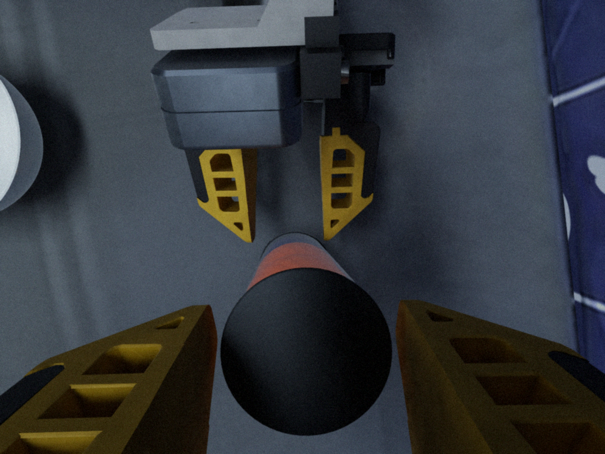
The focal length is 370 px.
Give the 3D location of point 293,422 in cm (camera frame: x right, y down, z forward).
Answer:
(-0.2, 4.8, 9.1)

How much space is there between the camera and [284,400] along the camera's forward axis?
90 mm

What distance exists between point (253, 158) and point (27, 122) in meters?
0.143

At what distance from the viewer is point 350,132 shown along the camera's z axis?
0.549ft

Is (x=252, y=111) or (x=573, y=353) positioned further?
(x=252, y=111)

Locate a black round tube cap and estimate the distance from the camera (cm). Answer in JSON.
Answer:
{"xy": [312, 371], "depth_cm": 9.0}

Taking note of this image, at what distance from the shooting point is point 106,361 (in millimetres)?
72

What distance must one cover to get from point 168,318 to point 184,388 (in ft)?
0.059

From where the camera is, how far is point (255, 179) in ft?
0.723

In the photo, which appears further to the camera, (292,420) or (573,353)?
(292,420)

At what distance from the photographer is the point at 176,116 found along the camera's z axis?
105 mm

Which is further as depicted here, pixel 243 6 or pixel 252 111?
pixel 243 6

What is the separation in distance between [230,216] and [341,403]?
0.409ft

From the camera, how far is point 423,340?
0.245 feet

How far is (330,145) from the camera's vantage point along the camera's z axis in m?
0.171

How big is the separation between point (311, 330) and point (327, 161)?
4.08 inches

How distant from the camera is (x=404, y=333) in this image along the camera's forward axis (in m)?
0.091

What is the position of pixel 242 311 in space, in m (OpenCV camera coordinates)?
(-0.014, 0.020, 0.089)
